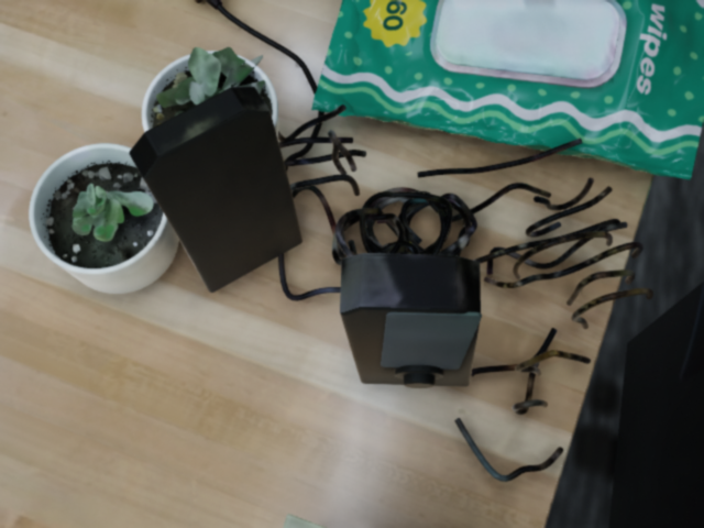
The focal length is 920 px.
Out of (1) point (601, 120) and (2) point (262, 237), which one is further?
(1) point (601, 120)

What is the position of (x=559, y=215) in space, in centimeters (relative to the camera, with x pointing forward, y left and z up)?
(55.3, -12.4, 2.9)

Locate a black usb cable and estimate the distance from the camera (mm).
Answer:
[216,2], 631 mm

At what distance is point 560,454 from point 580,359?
57 mm

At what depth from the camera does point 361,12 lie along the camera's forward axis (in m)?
0.612

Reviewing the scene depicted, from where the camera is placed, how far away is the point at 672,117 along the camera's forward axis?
57.6 cm

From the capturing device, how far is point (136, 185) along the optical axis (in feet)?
1.826

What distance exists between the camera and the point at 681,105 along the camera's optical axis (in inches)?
22.82

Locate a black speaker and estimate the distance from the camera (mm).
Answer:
(222, 227), 506 mm

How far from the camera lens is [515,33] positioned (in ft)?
1.933

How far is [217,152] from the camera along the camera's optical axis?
43.9 cm

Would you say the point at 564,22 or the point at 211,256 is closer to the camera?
the point at 211,256

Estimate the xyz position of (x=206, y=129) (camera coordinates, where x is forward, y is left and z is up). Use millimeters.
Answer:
(420, 66, 61)

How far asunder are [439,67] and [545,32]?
2.75 inches

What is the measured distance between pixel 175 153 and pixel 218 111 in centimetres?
2.7

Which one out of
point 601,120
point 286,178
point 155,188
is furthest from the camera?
point 601,120

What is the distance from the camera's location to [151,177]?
42.6cm

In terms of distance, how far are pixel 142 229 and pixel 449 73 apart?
220mm

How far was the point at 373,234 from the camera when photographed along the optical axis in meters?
0.579
